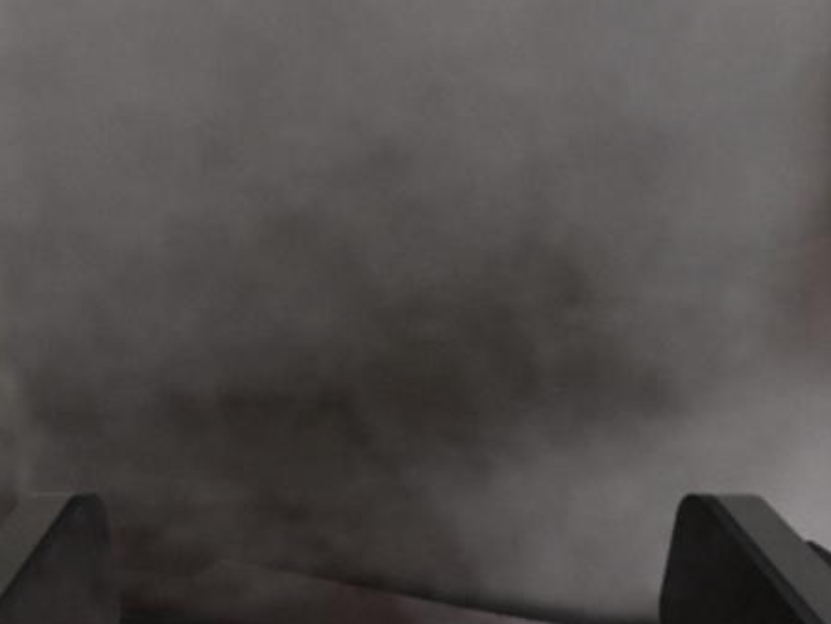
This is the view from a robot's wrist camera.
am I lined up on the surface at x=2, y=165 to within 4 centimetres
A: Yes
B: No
B
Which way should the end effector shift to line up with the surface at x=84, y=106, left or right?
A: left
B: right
A
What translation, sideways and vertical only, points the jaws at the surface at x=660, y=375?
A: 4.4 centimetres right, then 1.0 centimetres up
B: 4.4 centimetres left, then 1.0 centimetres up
A
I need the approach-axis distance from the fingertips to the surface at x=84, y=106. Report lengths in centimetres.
1.4 centimetres.
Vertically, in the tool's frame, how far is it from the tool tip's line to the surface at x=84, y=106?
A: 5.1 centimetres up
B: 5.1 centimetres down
A
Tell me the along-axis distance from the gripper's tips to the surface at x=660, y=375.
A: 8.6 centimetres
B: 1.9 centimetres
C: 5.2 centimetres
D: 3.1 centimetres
D
